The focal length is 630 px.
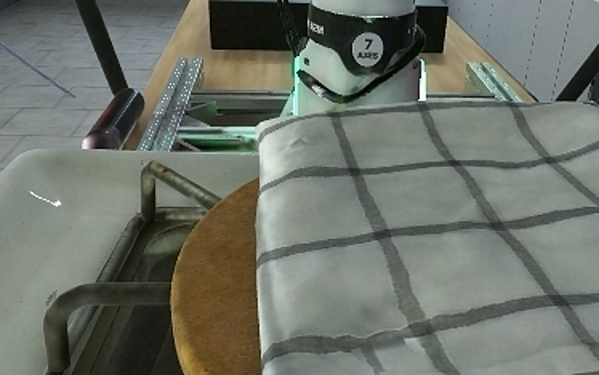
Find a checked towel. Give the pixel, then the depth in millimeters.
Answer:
(575, 265), 179 millimeters

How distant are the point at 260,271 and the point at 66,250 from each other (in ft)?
0.476

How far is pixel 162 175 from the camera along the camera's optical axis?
0.281m

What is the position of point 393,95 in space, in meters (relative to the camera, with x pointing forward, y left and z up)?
(0.686, -0.102, 0.100)

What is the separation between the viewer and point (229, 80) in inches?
40.84

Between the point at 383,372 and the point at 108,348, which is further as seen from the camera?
the point at 108,348

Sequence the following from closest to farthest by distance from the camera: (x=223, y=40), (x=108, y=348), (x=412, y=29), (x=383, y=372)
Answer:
(x=383, y=372) < (x=108, y=348) < (x=412, y=29) < (x=223, y=40)

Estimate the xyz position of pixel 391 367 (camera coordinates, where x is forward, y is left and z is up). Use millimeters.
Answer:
(146, -21, -42)

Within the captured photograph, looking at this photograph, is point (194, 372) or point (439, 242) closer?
point (194, 372)

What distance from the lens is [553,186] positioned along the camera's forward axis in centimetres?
21.7

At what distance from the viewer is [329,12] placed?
65.2cm

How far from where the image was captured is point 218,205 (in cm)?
23.0

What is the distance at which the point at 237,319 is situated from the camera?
0.576ft

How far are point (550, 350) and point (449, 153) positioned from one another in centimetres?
10.5

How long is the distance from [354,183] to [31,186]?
0.601 feet

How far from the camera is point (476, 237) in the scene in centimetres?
19.2

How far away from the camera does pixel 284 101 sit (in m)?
0.866

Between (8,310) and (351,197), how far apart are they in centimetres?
14.4
